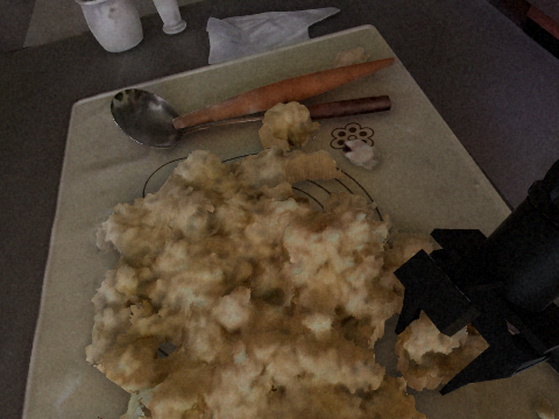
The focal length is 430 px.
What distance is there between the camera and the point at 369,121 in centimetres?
55.4

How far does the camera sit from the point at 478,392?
0.34 m

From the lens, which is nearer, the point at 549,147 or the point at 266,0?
the point at 266,0

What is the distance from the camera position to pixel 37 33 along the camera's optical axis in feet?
3.97

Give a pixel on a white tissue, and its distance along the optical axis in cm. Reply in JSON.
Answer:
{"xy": [256, 40], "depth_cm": 70.3}

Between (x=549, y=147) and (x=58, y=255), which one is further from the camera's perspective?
(x=549, y=147)

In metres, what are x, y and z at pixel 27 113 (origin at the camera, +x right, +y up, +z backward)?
(-0.404, 0.154, -0.692)

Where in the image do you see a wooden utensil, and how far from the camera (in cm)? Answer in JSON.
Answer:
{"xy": [236, 105], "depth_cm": 57.5}

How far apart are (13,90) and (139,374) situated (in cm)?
61.2

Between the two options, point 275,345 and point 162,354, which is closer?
point 275,345

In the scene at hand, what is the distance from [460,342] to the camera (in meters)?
0.35

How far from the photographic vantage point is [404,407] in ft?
1.02

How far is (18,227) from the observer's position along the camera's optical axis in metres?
0.54

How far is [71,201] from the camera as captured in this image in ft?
1.80

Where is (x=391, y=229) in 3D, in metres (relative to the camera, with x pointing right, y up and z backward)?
(0.117, -0.021, -0.438)

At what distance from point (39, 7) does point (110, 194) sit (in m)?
1.11

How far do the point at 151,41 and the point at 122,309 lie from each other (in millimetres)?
546

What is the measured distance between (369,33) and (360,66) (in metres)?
0.14

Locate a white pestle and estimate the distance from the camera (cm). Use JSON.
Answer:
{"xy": [164, 9], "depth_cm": 74.6}

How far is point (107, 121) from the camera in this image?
2.107 ft

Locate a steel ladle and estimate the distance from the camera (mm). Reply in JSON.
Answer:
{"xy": [141, 116], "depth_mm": 592}
